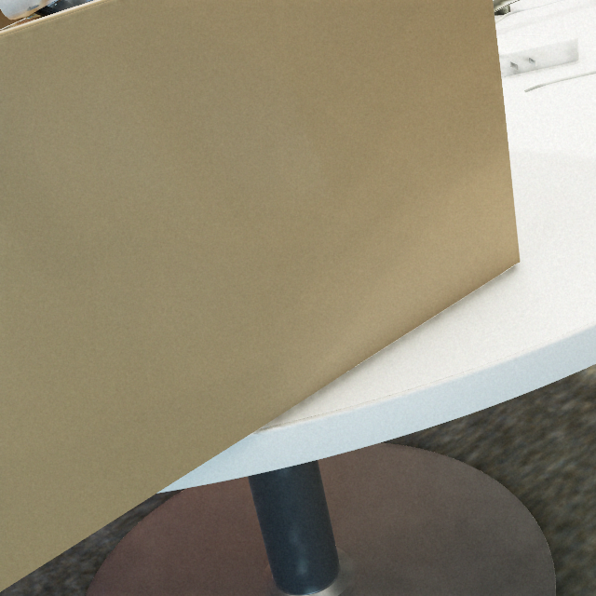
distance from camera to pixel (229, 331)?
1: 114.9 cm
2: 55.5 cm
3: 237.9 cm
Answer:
2: 55.5 cm
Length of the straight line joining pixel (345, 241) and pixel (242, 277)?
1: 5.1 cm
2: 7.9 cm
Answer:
2: 7.9 cm
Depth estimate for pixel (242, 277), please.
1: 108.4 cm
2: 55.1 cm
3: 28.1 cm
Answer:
2: 55.1 cm
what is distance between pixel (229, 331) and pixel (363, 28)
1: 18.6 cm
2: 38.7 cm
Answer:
1: 18.6 cm
